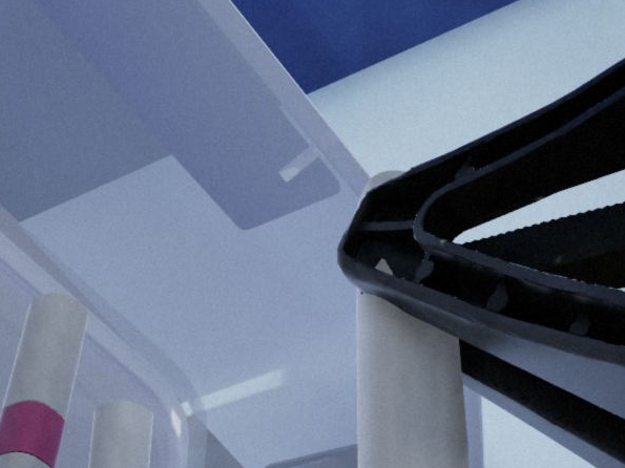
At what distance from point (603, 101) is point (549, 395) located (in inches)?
1.44

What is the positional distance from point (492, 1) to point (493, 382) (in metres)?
0.195

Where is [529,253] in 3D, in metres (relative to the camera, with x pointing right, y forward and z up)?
(0.030, 0.172, -0.003)

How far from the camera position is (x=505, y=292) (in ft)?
0.476

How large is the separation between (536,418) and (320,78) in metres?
0.215

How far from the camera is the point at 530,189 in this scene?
0.523 feet

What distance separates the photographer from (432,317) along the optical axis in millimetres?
153

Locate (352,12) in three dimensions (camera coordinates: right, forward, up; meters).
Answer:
(0.011, 0.344, 0.061)

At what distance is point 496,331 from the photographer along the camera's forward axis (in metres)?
0.139

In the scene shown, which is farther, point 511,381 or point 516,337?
point 511,381

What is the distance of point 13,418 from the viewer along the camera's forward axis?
0.870 feet

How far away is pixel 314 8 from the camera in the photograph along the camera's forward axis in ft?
1.129

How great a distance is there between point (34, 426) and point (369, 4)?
0.149 metres

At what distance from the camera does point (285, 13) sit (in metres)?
0.346

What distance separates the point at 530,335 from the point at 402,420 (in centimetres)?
2.3

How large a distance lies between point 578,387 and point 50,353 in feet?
0.541

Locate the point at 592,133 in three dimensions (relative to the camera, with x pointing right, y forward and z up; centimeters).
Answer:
(3.4, 15.2, 1.2)

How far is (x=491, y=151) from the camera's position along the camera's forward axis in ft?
0.537

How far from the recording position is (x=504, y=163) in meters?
0.157
